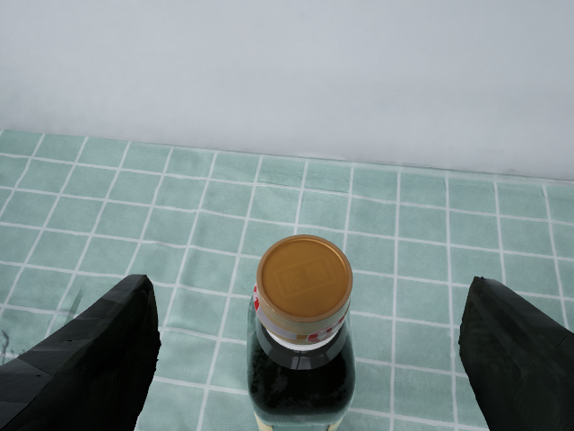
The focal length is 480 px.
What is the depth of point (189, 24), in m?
0.387
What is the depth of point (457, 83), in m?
0.406
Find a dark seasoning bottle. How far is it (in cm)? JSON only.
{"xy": [309, 318], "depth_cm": 15.1}
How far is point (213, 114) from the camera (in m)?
0.470
